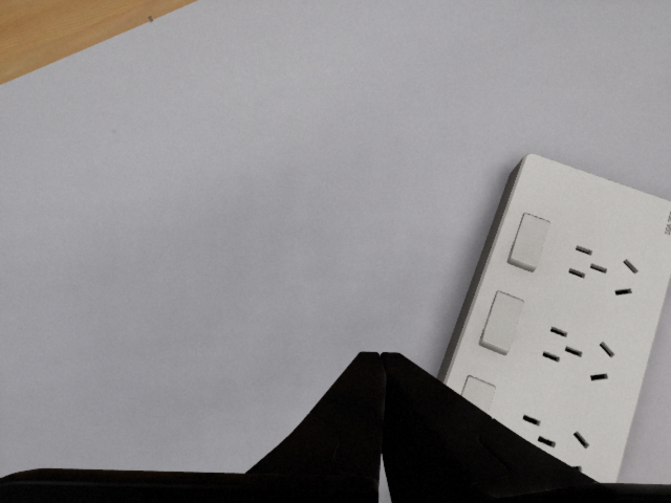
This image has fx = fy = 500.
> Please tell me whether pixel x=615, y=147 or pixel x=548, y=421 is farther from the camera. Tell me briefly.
The more distant is pixel x=615, y=147.
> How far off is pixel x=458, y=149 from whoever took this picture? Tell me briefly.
Around 11.8 inches.
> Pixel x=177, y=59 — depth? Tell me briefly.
Pixel x=177, y=59 sits about 12.7 inches away.
